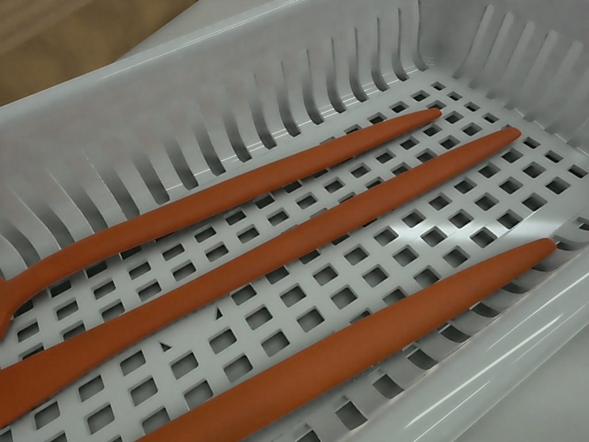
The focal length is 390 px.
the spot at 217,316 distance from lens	9.8 centimeters
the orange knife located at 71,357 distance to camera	8.6 centimeters
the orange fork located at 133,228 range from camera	9.9 centimeters
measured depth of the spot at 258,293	9.5 centimeters
